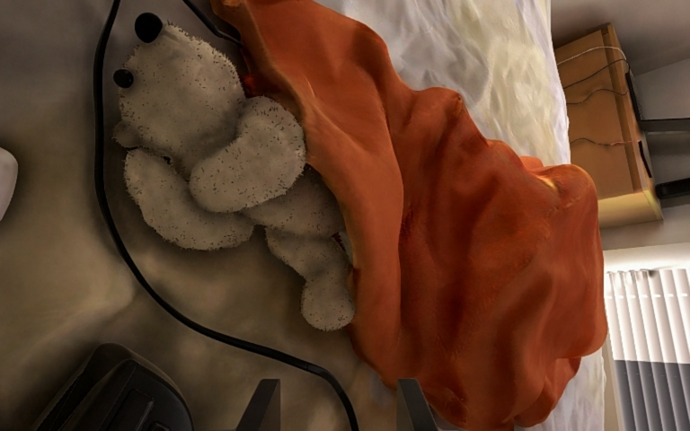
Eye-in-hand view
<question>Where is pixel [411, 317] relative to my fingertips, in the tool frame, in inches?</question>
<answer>right by 2.1 inches, down by 0.9 inches, forward by 6.6 inches</answer>
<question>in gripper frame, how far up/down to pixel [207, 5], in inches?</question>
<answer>up by 7.8 inches</answer>
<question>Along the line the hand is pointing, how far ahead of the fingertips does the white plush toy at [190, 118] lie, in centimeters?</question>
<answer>approx. 4.9 centimeters</answer>
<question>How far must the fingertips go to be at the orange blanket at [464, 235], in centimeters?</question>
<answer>approx. 20.7 centimeters</answer>
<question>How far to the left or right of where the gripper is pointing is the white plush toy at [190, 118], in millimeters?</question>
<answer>left by 70 millimeters</answer>
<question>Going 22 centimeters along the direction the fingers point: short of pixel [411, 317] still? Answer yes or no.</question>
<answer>no</answer>
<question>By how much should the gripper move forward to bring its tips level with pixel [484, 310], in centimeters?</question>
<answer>approx. 13.7 centimeters</answer>
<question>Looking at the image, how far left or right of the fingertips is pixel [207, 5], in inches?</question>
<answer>left by 3.5 inches</answer>
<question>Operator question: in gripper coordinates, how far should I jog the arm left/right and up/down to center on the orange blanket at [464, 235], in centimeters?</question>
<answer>right by 9.8 centimeters, up by 4.1 centimeters</answer>
